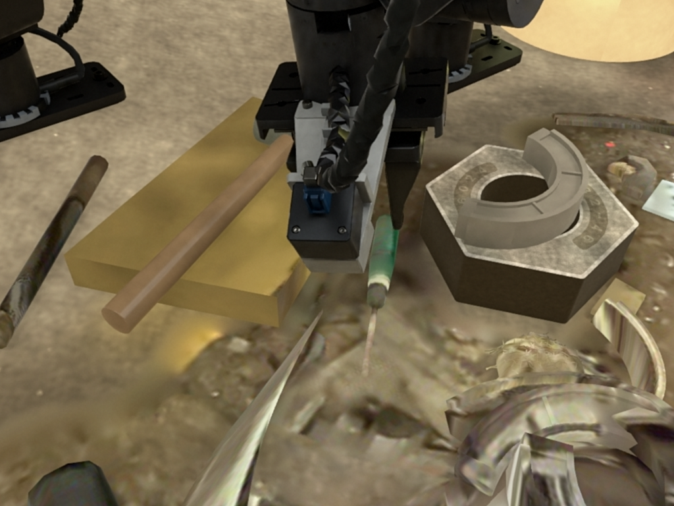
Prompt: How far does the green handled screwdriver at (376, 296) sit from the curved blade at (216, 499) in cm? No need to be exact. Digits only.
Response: 18

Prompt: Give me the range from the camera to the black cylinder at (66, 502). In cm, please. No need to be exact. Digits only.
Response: 32

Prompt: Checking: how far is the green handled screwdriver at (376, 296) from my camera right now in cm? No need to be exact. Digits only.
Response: 45

